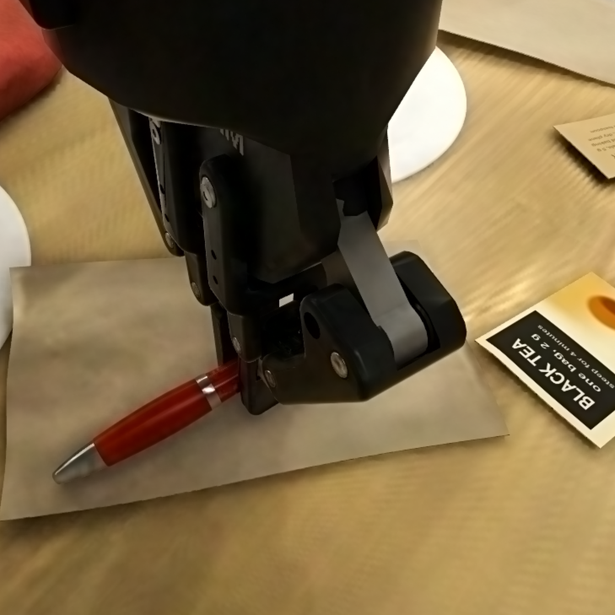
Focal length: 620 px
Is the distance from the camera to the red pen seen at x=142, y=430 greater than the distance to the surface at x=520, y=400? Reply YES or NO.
NO
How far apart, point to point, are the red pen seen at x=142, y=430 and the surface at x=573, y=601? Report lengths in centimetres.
14.1 cm
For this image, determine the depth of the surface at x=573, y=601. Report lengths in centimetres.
18.4 cm
